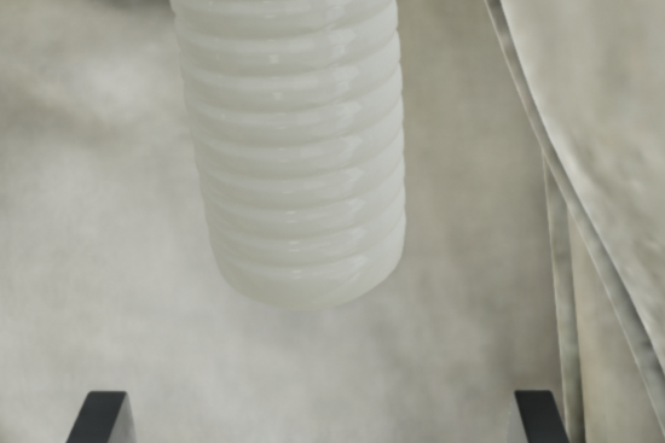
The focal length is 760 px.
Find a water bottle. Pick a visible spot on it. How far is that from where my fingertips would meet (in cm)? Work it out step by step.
Where the fingertips would meet: at (323, 397), depth ≈ 15.3 cm
Water bottle: at (327, 115), depth ≈ 18.6 cm
Forward = object depth - fingertip depth = 18.6 - 15.3 = 3.3 cm
Right of the fingertips ≈ 0.0 cm
Down from the fingertips ≈ -5.9 cm
Straight-line distance = √(forward² + right² + down²) = √(3.3² + 0.0² + (-5.9)²) = 6.8 cm
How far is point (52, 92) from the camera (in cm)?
24.4
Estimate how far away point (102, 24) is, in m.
0.249
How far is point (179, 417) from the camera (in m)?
0.238
